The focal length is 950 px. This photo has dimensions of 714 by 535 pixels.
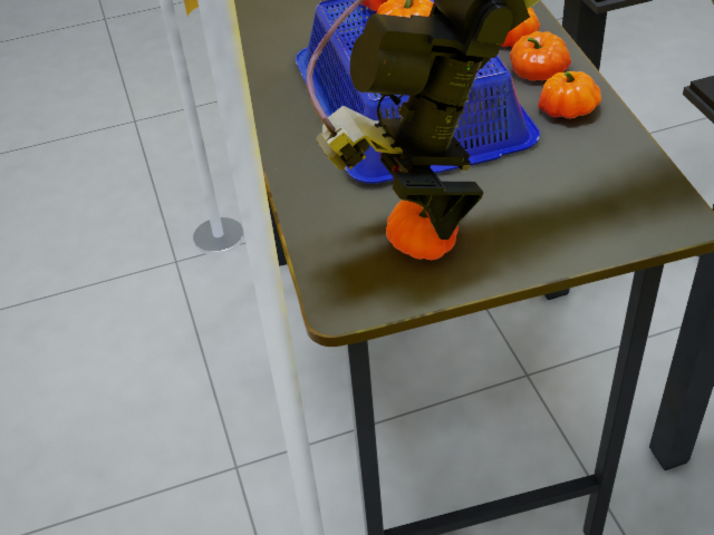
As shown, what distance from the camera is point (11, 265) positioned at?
7.302ft

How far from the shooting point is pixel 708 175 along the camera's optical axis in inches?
90.50

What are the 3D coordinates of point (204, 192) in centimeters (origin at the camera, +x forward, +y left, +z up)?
(213.8, 34.3, 17.0)

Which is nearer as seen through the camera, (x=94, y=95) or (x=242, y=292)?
(x=242, y=292)

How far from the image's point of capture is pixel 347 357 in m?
1.155

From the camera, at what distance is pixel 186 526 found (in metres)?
1.703

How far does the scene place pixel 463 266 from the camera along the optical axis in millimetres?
1081

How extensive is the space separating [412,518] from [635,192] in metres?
0.794

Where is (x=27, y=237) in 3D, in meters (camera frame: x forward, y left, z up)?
(2.293, 0.796, 0.071)

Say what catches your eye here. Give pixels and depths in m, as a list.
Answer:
- orange pumpkin [550, 49]: 1.308 m
- blue plastic basket [524, 127]: 1.228 m

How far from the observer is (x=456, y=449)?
5.851ft

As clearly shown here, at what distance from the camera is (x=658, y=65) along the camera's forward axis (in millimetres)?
2647

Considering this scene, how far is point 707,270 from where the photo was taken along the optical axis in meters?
1.397

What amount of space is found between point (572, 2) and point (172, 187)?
1.190m

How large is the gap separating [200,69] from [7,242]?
813 millimetres

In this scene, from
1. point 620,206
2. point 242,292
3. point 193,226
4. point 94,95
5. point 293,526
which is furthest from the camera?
point 94,95

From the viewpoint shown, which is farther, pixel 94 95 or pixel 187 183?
pixel 94 95

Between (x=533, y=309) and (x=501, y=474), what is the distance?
422 mm
